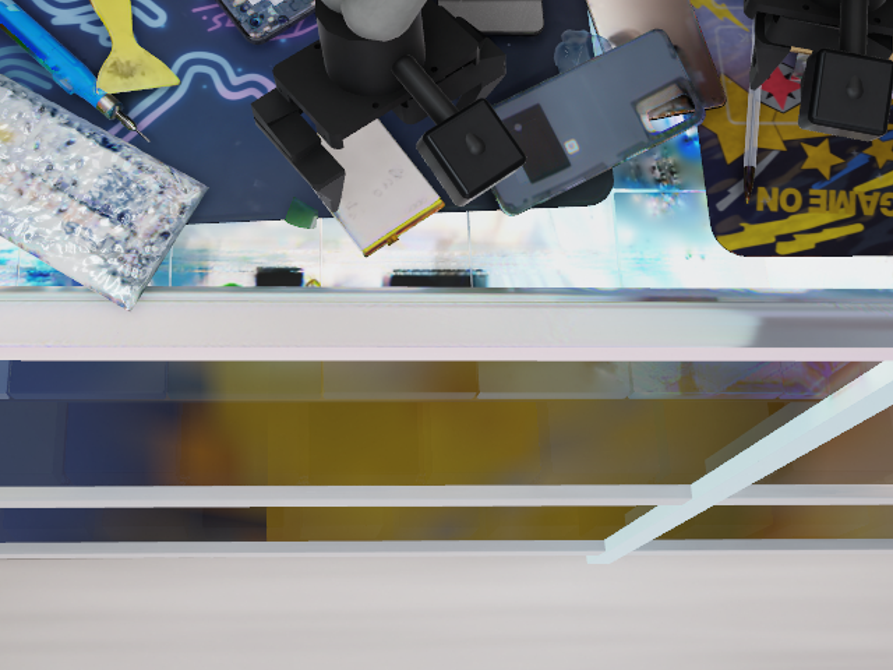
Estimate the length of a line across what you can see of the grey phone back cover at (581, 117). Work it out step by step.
Physical size ≈ 7.2 cm
Opposite edges: (559, 73), (607, 170)
Apparent size = √((607 - 559)² + (170 - 73)²) = 108 px
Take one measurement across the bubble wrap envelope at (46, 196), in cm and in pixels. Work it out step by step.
Physical size ≈ 9.5 cm
Opposite edges: (17, 246), (90, 123)
Apparent size = √((90 - 17)² + (246 - 123)²) = 143 px
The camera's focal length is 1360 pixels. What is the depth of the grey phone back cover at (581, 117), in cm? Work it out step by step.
Distance = focal length × physical size / apparent size = 1360 × 7.2 / 108 = 90.7 cm
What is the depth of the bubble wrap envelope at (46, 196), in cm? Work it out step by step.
Distance = focal length × physical size / apparent size = 1360 × 9.5 / 143 = 90.3 cm
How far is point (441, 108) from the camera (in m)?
0.713
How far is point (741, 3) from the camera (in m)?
0.959
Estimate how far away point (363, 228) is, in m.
0.875
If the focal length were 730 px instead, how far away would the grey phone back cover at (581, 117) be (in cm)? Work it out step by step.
Distance = focal length × physical size / apparent size = 730 × 7.2 / 108 = 48.7 cm
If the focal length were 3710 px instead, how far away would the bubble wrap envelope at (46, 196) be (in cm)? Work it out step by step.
Distance = focal length × physical size / apparent size = 3710 × 9.5 / 143 = 246.5 cm
